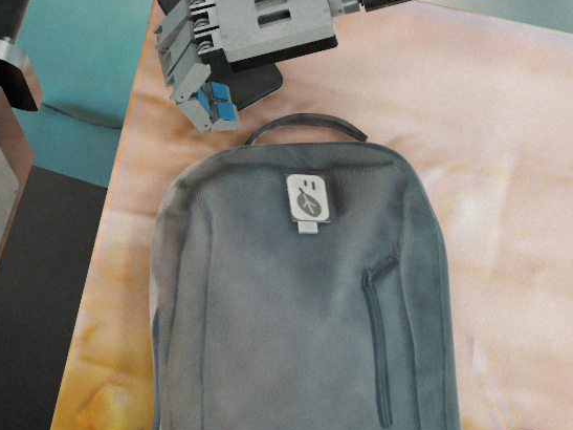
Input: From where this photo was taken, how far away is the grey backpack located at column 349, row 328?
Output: 2.04 m
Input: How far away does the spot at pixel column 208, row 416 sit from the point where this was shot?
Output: 2.03 m
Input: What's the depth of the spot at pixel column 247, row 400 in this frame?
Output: 2.02 m
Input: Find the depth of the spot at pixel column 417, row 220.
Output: 2.10 m
